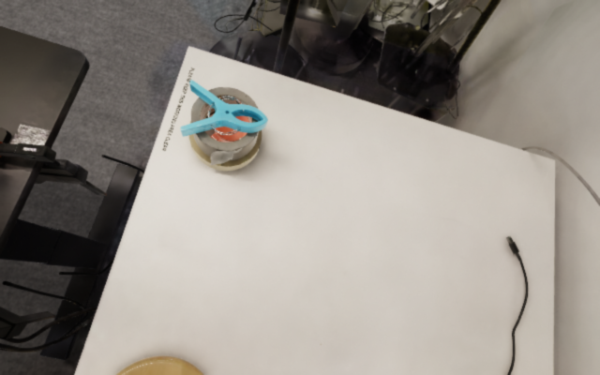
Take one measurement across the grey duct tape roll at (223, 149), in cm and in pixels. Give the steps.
Actual size ≈ 7.8 cm
Edges: (200, 148), (252, 148)
Size in pixels = 252 − 200 = 52 px
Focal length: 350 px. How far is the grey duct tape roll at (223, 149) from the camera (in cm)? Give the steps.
Depth = focal length × actual size ÷ size in pixels = 350 × 7.8 ÷ 52 = 52.5 cm
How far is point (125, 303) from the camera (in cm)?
50.3
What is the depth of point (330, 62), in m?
1.437
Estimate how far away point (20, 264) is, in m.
1.114
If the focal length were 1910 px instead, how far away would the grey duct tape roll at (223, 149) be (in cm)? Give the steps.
Depth = focal length × actual size ÷ size in pixels = 1910 × 7.8 ÷ 52 = 286.5 cm
